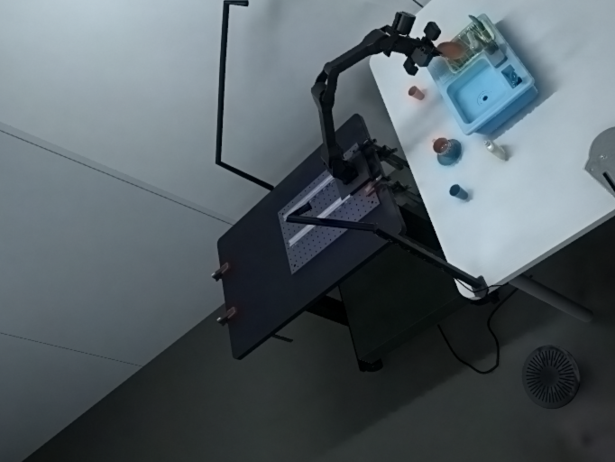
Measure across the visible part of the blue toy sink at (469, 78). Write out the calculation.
Actual span ~ 27.0 cm
Opposite edges: (443, 98), (511, 47)
Span in the image = sqrt((511 - 443)**2 + (98 - 47)**2) = 85 px
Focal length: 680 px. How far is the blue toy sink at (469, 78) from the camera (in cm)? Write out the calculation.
Depth = focal length * actual span / span in the image = 680 * 27.0 / 85 = 216.0 cm
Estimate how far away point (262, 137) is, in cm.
312.8
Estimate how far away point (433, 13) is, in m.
2.662
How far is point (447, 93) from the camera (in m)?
2.297
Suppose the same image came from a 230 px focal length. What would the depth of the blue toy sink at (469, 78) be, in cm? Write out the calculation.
Depth = focal length * actual span / span in the image = 230 * 27.0 / 85 = 73.1 cm
